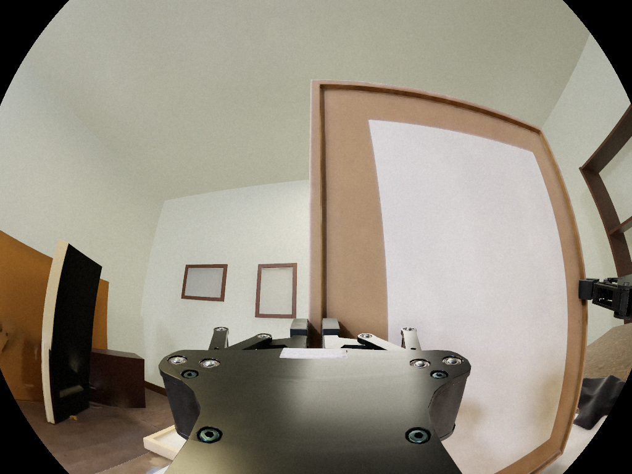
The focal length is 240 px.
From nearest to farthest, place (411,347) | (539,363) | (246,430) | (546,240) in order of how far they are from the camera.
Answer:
(246,430)
(411,347)
(539,363)
(546,240)

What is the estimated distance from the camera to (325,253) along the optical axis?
0.131 meters

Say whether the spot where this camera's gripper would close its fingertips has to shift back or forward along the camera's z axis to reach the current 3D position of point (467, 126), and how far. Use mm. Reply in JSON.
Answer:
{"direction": "forward", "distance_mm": 42}

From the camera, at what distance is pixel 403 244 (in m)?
0.133

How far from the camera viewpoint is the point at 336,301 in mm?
124

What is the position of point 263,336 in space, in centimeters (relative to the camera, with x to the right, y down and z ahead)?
(-2.2, 4.1, 9.1)

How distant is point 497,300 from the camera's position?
12.3 centimetres

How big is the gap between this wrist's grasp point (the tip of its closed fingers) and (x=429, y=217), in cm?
9.8

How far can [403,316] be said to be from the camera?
0.399ft

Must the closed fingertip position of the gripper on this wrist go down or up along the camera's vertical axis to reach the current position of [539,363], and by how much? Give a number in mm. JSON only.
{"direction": "down", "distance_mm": 49}

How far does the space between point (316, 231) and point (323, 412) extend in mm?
100

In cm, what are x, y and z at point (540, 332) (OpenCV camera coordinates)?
(17.6, 7.5, 11.4)

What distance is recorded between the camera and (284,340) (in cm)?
9.5

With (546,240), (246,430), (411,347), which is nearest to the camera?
(246,430)

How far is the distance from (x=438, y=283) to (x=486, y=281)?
4.0cm

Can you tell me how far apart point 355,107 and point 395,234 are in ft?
0.342

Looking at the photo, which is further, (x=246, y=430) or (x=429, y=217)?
(x=429, y=217)

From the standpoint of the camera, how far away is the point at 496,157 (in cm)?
15.4

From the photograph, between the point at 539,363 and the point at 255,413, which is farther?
the point at 539,363

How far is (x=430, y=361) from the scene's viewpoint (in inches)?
2.20

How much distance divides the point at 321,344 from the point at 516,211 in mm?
178

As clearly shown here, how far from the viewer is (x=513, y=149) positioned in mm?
159

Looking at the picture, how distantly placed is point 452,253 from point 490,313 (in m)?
0.051

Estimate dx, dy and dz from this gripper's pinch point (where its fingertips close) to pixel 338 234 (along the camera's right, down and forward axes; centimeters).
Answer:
(1.3, -5.3, 1.4)

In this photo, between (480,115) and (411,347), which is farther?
(480,115)

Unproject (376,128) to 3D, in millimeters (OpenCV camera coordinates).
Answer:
(45, -80, 156)

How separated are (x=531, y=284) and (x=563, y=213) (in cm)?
10.5
